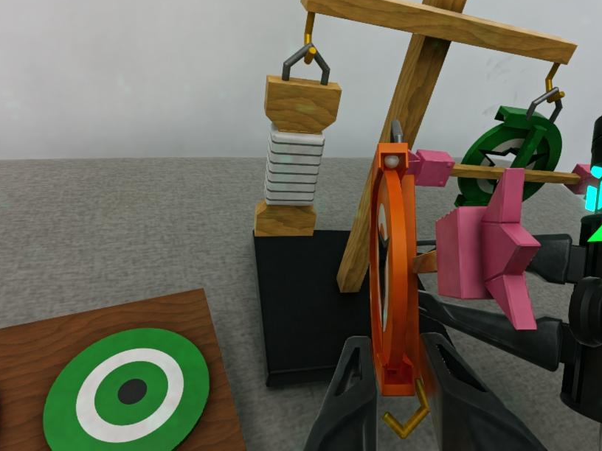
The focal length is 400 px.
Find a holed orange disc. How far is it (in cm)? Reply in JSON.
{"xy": [392, 253], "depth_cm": 9.8}
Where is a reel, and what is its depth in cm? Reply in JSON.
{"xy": [319, 105], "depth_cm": 16.5}
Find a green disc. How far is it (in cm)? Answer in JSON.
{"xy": [108, 408], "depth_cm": 14.7}
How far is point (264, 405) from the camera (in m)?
0.23
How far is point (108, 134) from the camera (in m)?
0.56
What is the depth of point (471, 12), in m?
0.65
